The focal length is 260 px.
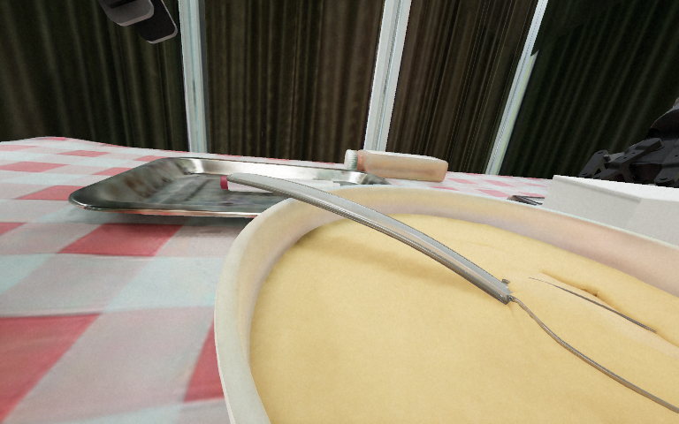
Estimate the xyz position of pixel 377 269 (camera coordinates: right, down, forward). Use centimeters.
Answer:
(0.9, 1.4, 6.2)

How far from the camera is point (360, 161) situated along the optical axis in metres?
0.388

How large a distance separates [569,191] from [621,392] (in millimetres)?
209

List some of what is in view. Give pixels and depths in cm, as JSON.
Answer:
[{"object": "bowl", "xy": [621, 254], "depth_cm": 7.9}, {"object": "grey spoon", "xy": [409, 234], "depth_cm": 6.0}]

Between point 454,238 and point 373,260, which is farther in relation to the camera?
point 454,238

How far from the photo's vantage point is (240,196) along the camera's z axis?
23.5cm

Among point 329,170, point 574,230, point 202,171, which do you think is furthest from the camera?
point 329,170

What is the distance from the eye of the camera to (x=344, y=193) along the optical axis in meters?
0.091

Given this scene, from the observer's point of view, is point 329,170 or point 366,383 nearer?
point 366,383

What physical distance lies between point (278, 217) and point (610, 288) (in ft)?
0.295

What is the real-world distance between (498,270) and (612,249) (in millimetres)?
47

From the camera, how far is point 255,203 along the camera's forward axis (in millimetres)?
221

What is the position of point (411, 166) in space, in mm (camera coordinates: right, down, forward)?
(111, -70, 394)

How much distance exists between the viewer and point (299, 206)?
0.243ft

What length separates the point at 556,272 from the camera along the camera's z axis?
7.5 cm

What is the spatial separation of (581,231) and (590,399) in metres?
0.072

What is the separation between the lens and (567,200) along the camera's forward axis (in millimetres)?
195

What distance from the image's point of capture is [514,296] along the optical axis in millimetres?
54
